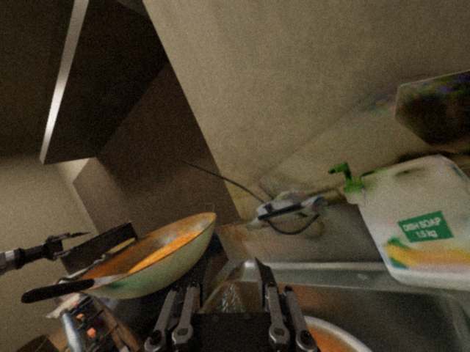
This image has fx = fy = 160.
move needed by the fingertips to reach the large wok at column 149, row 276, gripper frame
The move is 231 millimetres left, 174 millimetres down and 241 millimetres forward.
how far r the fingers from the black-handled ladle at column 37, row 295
Approximately 393 millimetres.
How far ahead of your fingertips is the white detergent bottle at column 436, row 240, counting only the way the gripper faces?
About 74 millimetres, forward only.
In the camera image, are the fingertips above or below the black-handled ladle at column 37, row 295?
In the camera image, the fingertips are above the black-handled ladle at column 37, row 295.
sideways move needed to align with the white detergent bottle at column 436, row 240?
From here, 340 millimetres right.
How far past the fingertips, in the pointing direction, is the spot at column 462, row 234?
55 millimetres.
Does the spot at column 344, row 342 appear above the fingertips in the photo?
No.
